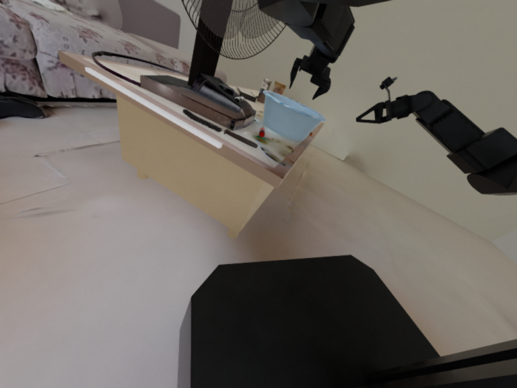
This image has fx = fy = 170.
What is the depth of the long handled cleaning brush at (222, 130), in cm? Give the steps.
Actual size ≈ 22.1 cm
Edges: (183, 111), (256, 147)
Apparent size = √((256 − 183)² + (147 − 111)²) = 81 px
Distance from the camera = focal length × actual size / apparent size = 170 × 22.1 / 81 = 46.4 cm
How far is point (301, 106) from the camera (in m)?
0.812
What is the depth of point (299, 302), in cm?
41.1
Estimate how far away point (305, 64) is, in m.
0.556
